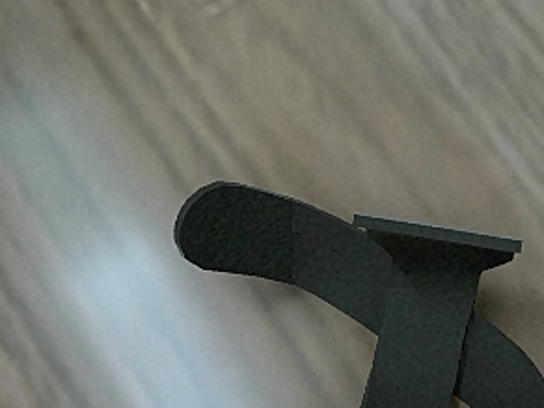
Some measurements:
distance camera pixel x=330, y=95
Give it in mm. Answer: 126 millimeters
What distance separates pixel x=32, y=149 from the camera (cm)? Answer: 13.1 centimeters
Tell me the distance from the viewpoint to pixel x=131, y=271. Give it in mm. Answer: 122 millimeters
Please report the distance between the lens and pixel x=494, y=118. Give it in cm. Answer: 12.1 centimeters
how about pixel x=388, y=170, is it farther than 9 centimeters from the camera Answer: Yes
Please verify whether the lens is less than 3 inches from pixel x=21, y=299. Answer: No
